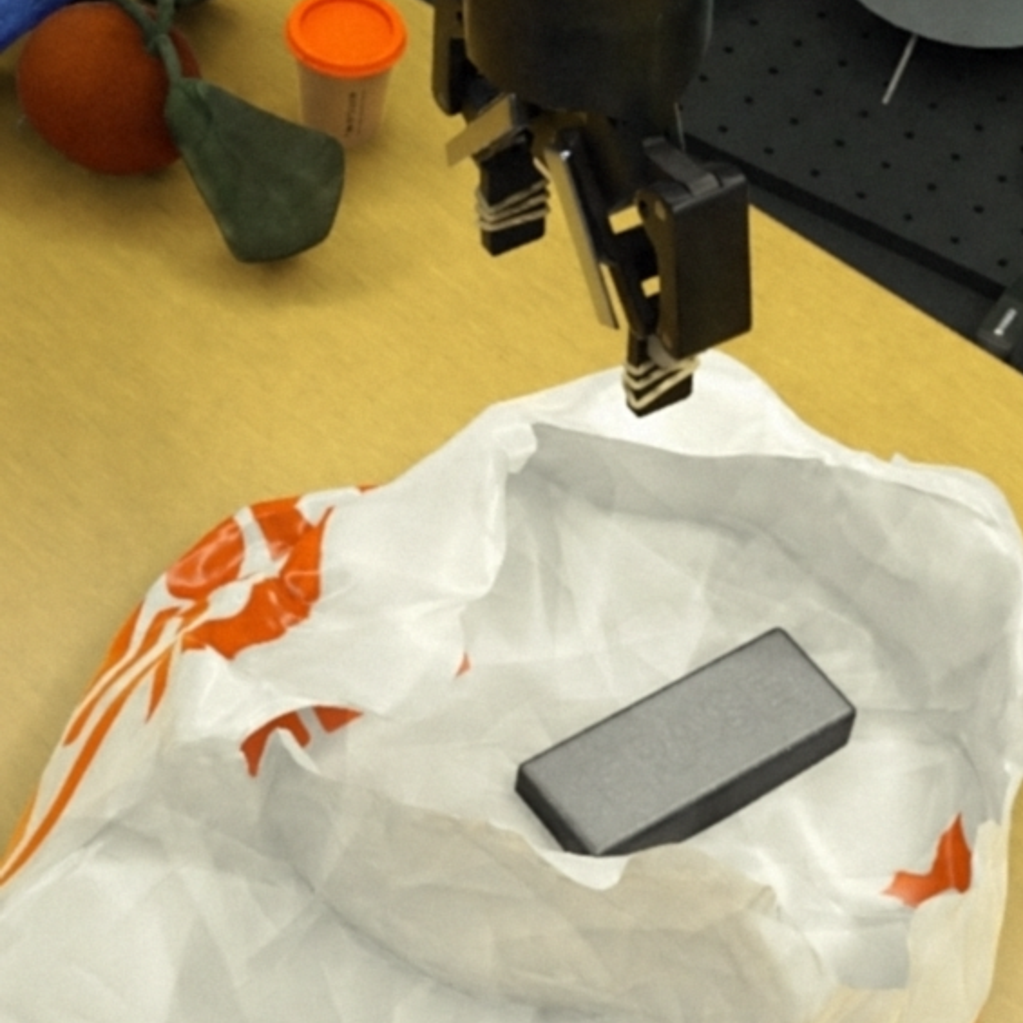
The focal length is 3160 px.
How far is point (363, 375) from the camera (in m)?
1.299
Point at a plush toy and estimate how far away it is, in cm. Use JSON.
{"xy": [82, 87], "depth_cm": 129.7}
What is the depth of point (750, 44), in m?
1.564
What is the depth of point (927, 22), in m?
1.519
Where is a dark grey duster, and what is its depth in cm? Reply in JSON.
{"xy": [725, 750], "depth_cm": 116.0}
